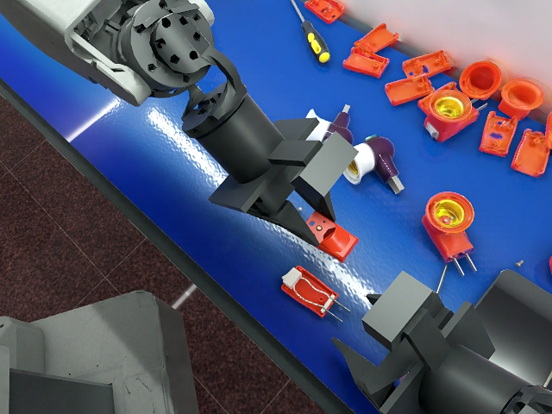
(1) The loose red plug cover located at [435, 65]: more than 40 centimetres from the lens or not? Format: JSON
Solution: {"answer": true}
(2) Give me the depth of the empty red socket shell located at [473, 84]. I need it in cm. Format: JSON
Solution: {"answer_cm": 53.3}
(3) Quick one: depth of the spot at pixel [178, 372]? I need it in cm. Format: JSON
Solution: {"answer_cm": 100.9}
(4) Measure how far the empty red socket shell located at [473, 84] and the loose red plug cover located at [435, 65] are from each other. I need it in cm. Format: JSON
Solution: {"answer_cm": 5.5}
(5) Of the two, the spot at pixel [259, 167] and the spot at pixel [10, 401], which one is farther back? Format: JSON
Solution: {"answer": "spot at pixel [10, 401]"}
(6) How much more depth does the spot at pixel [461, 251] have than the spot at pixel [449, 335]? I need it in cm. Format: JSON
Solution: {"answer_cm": 11.8}
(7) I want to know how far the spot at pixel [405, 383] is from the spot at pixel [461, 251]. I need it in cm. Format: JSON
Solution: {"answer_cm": 17.7}
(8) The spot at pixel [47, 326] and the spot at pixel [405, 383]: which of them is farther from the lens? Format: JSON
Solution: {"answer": "spot at pixel [47, 326]"}
